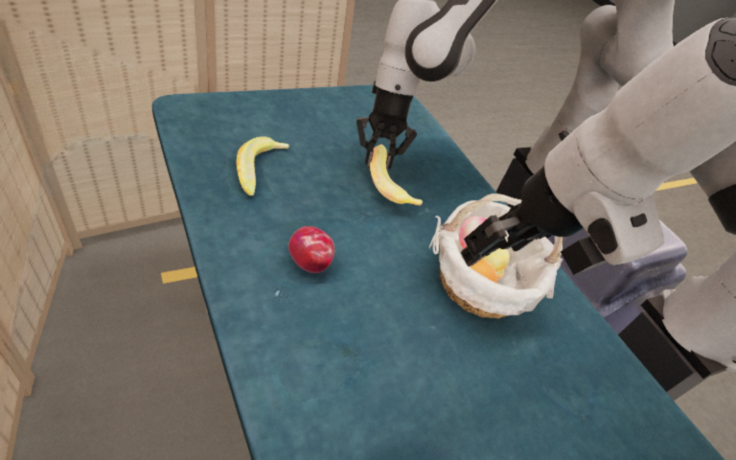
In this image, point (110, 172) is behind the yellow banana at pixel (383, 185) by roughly 0.52m.
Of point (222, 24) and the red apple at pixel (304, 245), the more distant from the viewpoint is point (222, 24).
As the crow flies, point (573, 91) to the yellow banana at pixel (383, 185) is 0.50m.
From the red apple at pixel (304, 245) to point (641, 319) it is 0.71m.
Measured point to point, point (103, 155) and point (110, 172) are 0.07m apart.
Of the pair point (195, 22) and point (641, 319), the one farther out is point (195, 22).
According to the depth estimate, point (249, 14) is 1.38m from the camera.
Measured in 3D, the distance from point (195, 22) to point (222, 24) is 0.08m.
